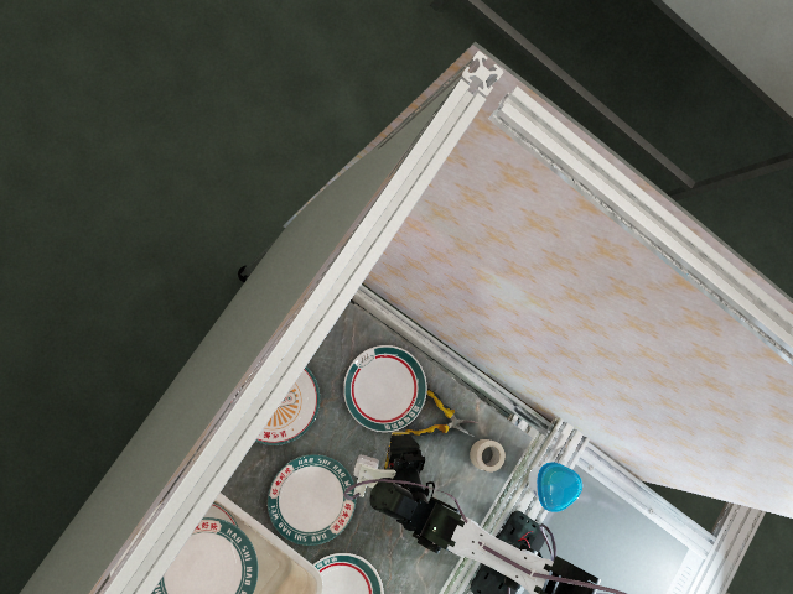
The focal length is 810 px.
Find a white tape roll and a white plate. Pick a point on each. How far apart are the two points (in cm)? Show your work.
White tape roll: at (498, 448), depth ≈ 174.4 cm
White plate: at (385, 384), depth ≈ 171.1 cm
Difference across the image ≈ 28.0 cm
Depth difference = 174.4 - 171.1 = 3.3 cm
Straight-line distance = sqrt(difference across the image^2 + depth difference^2) = sqrt(28.0^2 + 3.3^2) = 28.2 cm
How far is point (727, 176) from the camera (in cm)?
255.5
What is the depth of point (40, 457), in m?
2.224
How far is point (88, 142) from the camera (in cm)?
232.2
